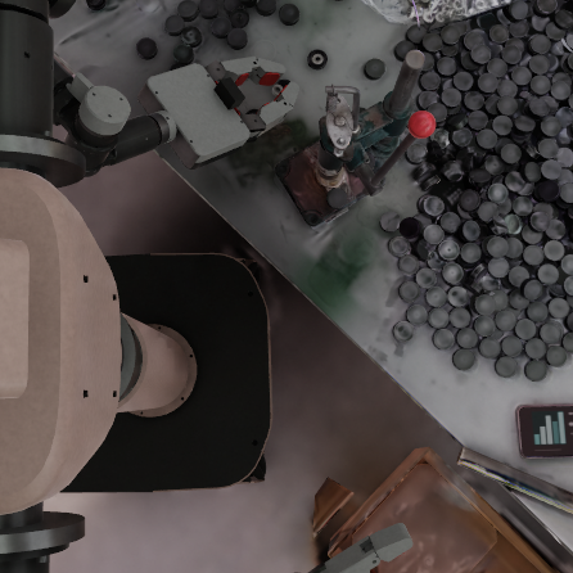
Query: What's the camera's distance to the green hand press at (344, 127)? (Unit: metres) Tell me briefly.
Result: Looks like 1.20 m.
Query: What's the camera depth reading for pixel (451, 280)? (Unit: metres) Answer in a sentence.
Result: It's about 1.45 m away.
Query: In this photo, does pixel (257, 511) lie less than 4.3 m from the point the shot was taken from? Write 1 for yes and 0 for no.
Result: 1
